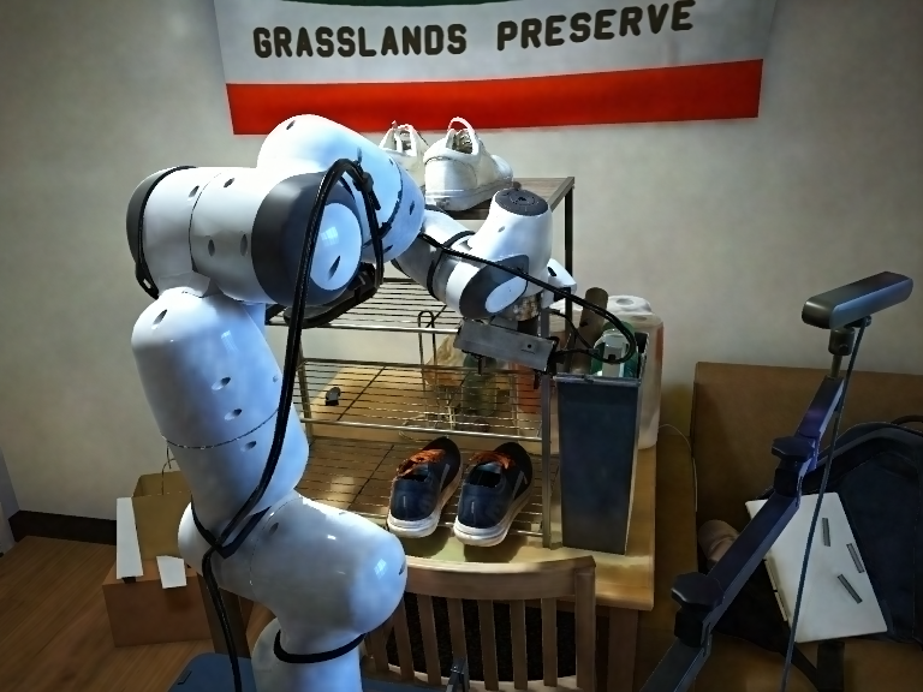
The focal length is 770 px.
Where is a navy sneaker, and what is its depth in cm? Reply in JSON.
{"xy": [508, 470], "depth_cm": 145.7}
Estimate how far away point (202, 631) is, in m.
2.306
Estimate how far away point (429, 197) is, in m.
1.205
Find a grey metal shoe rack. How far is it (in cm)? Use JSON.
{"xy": [545, 405], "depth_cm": 132.0}
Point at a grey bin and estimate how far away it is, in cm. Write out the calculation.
Pixel: (615, 415)
Edges: (558, 436), (638, 443)
Apparent size = sqrt((638 - 558)**2 + (443 - 436)**2) = 80 px
Actual size ~ 13.6 cm
Depth = focal length * actual size / apparent size = 770 * 13.6 / 80 = 130.9 cm
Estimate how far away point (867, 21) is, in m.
1.673
